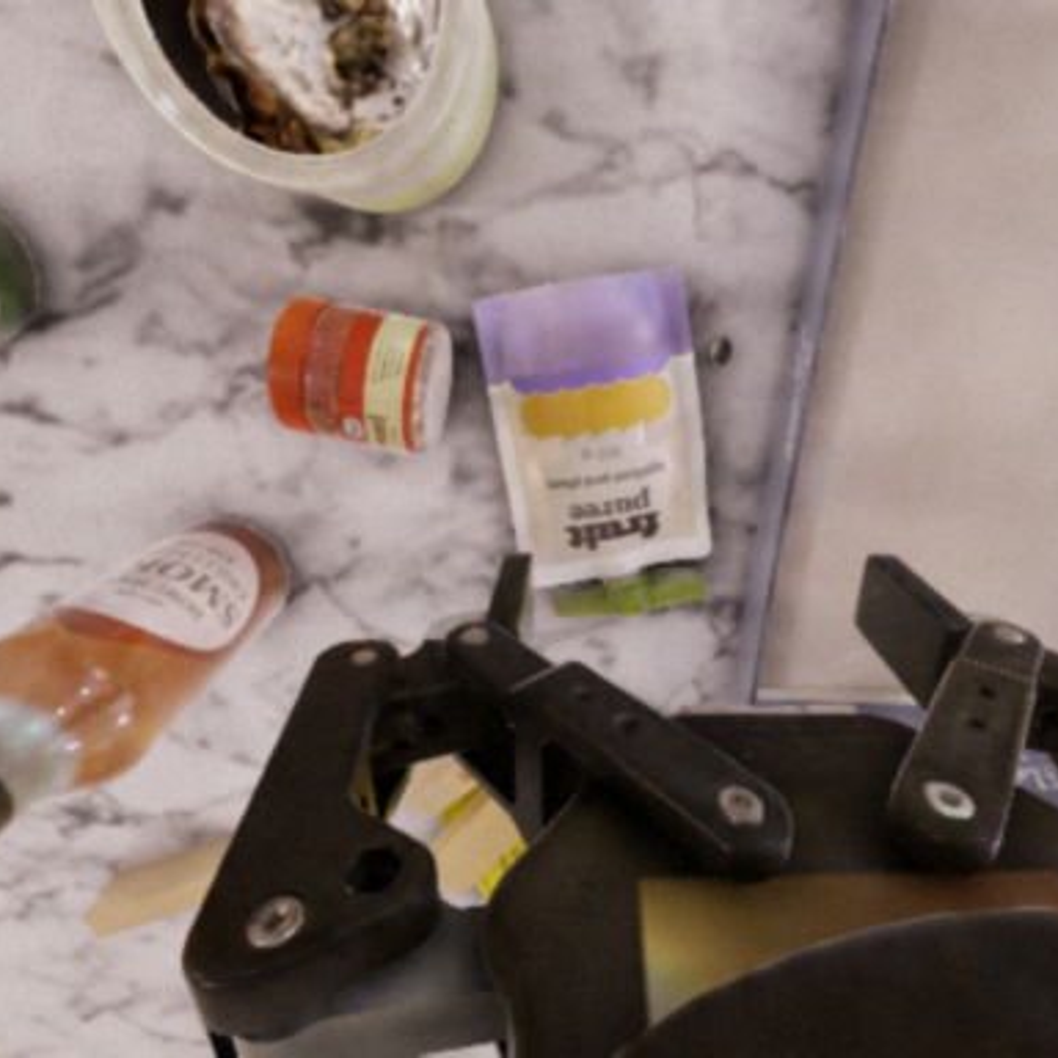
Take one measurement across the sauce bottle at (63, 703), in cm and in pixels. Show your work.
Physical span ≈ 4.7 cm
Opposite edges: (13, 631), (116, 779)
Apparent span = √((116 − 13)² + (779 − 631)²) = 180 px
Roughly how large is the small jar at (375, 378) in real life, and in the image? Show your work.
Physical span ≈ 5.0 cm
Opposite edges: (303, 364), (448, 393)
Apparent span = √((448 − 303)² + (393 − 364)²) = 148 px
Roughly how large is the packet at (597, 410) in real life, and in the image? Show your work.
Physical span ≈ 11.4 cm
Opposite edges: (575, 279), (626, 580)
Apparent span = √((626 − 575)² + (580 − 279)²) = 305 px
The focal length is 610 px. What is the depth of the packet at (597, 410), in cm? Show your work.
Distance = focal length × physical span / apparent span = 610 × 11.4 / 305 = 22.8 cm
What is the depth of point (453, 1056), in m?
0.37
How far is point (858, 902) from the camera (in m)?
0.07
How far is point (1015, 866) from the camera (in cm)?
7.2
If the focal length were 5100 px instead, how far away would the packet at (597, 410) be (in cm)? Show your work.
Distance = focal length × physical span / apparent span = 5100 × 11.4 / 305 = 190.6 cm
